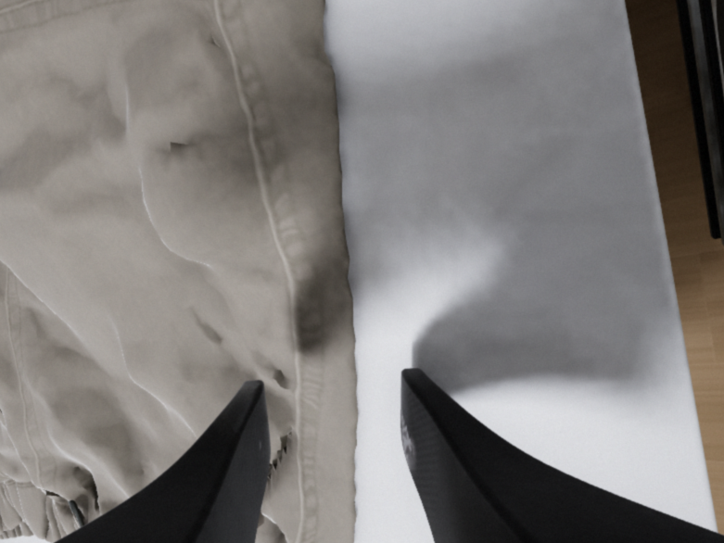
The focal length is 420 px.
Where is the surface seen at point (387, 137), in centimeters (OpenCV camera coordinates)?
(0.5, -3.3, 10.4)

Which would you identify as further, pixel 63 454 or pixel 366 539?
pixel 63 454

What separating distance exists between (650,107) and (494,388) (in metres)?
0.714

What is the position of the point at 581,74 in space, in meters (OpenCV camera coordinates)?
(0.042, -0.038, 0.087)

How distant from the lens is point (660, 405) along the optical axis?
0.105 metres

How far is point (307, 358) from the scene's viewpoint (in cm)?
13.3

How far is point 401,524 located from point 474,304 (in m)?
0.091

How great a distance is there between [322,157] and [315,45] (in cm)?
2.6

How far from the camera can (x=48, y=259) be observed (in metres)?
0.143

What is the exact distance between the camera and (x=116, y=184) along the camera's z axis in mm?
125

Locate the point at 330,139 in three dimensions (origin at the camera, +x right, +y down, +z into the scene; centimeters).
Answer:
(-0.9, -3.3, 10.6)

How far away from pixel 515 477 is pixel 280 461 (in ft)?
0.367

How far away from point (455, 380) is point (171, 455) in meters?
0.128

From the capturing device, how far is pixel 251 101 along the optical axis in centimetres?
10.0

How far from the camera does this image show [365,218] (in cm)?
11.4

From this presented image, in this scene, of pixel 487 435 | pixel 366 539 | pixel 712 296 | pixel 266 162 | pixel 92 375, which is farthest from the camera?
pixel 712 296

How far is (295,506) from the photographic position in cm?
15.4

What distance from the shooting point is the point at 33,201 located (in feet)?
0.430

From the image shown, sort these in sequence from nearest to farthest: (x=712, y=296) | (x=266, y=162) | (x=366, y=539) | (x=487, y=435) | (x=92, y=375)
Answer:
1. (x=487, y=435)
2. (x=266, y=162)
3. (x=366, y=539)
4. (x=92, y=375)
5. (x=712, y=296)

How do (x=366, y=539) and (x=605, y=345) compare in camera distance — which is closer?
(x=605, y=345)

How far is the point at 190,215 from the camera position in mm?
105

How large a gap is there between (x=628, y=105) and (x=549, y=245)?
0.100 feet

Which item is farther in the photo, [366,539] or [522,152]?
[366,539]
